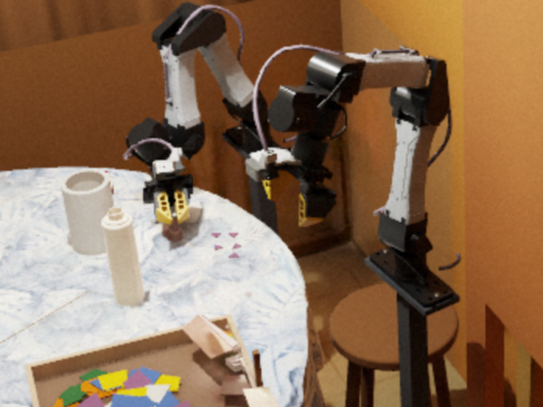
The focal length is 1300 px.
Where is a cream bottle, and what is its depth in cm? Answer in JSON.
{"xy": [131, 272], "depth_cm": 243.7}
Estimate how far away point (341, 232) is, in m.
3.934
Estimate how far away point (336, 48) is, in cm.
363.3
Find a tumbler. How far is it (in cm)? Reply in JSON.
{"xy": [92, 193], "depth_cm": 255.1}
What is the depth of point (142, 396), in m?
2.153
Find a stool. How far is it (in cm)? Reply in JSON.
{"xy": [374, 330], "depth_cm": 285.8}
